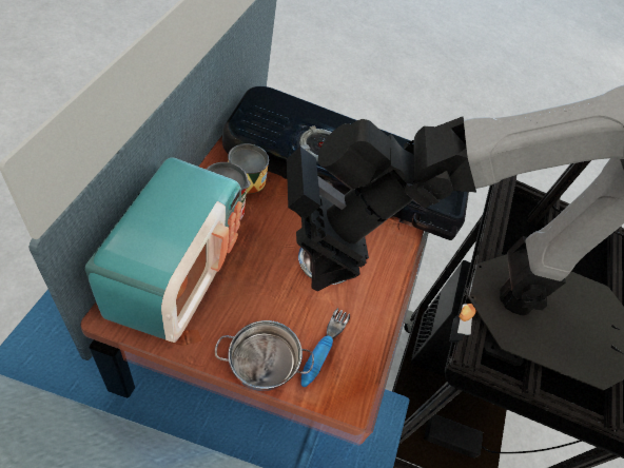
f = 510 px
Operator: Estimate depth: the surface at 556,228. In centimeters, please.
Robot: 63.6 cm
Operator: Estimate depth: the fork at 318,356. In centimeters, please.
Robot: 74.1 cm
Operator: Estimate depth: the surface at 597,333. In centimeters, please.
Robot: 76.4 cm
